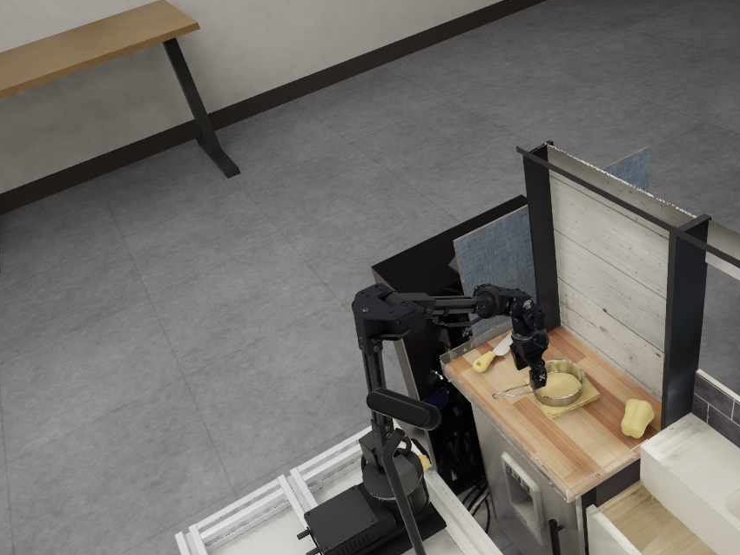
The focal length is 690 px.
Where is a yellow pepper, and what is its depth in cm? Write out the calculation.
Pixel: (635, 429)
Endpoints: (633, 437), (642, 399)
Span in pixels = sqrt((642 - 633)^2 + (437 - 399)^2) = 39 px
Actual span ≈ 6.4 cm
Depth = focal length * actual span / span in pixels = 690 * 6.4 / 39 = 113.2 cm
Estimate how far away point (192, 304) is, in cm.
271.1
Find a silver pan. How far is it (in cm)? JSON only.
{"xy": [547, 401], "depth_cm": 124.3}
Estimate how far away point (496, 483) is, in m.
1.523
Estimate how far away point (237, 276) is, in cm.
280.3
